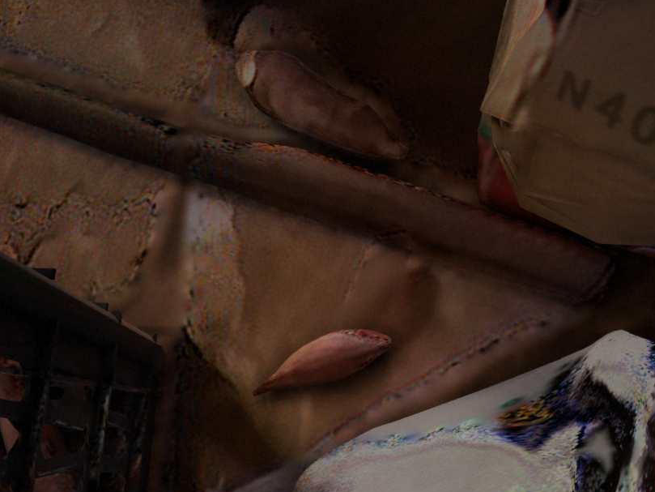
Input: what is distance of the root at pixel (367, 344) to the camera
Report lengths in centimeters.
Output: Approximately 36.5 cm
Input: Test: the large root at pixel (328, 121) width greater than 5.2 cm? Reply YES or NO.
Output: NO
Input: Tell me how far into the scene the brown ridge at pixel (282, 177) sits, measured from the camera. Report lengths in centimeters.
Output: Approximately 40.4 cm
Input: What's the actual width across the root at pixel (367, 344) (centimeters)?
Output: Approximately 2.8 cm
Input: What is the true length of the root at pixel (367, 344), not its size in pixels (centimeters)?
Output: Approximately 9.1 cm
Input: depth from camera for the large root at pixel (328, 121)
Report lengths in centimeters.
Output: Approximately 39.8 cm
